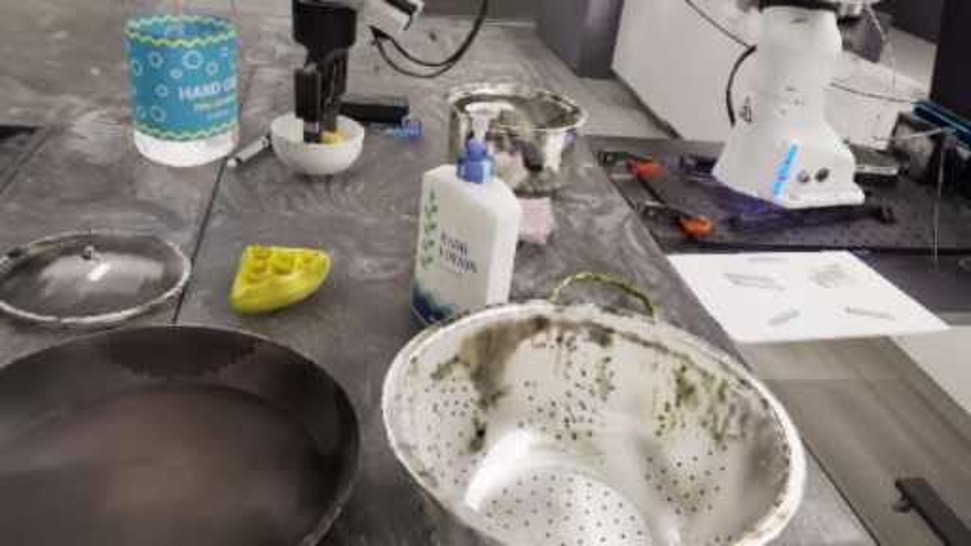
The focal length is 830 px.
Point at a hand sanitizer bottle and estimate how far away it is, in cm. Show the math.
Position in the image: (165, 44)
Opposite edges: (131, 83), (236, 82)
Apparent size = sqrt((236 - 131)^2 + (83 - 82)^2) = 105 px
Physical size: about 11.8 cm
Depth = focal length * physical size / apparent size = 830 * 11.8 / 105 = 93.3 cm
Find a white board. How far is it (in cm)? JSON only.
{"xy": [759, 291], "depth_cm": 102.9}
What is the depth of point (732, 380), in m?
0.541
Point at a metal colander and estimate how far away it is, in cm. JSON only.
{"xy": [579, 395], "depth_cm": 60.5}
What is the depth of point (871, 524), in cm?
213.3
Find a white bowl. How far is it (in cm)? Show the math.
Position in the image: (302, 158)
Opposite edges: (273, 142), (361, 146)
Apparent size = sqrt((361 - 273)^2 + (146 - 142)^2) = 88 px
Physical size: about 10.5 cm
Depth = focal length * physical size / apparent size = 830 * 10.5 / 88 = 99.0 cm
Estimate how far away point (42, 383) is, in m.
0.590
